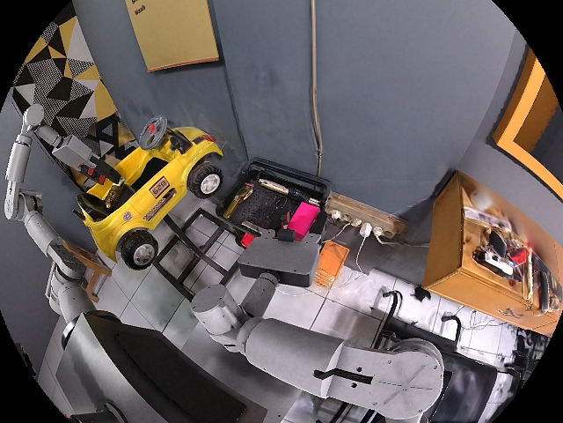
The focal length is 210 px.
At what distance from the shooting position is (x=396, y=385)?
11.8 centimetres

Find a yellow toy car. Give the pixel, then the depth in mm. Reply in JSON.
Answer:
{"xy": [126, 226], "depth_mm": 582}

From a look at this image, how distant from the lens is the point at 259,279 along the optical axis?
399mm

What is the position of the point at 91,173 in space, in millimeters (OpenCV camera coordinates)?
(-781, -157, 574)

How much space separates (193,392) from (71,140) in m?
0.76

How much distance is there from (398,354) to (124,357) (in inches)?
14.03

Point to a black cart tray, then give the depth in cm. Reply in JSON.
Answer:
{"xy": [248, 173], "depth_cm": 88.2}

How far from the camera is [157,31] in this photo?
0.49m

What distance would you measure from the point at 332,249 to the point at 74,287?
1.06 meters

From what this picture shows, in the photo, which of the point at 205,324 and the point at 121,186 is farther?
the point at 121,186

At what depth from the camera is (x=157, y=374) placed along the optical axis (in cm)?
20.3

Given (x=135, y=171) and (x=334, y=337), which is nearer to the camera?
(x=334, y=337)

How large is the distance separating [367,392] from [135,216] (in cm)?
79.5

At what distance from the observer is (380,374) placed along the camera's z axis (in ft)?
0.44

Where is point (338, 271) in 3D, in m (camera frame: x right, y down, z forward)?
(0.281, 0.299, 0.962)

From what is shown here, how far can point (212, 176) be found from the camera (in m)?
0.85

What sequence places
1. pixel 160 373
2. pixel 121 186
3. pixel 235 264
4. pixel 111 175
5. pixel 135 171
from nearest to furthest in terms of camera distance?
pixel 160 373, pixel 111 175, pixel 121 186, pixel 135 171, pixel 235 264

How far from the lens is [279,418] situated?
50.3 centimetres

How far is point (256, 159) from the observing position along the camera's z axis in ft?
2.77
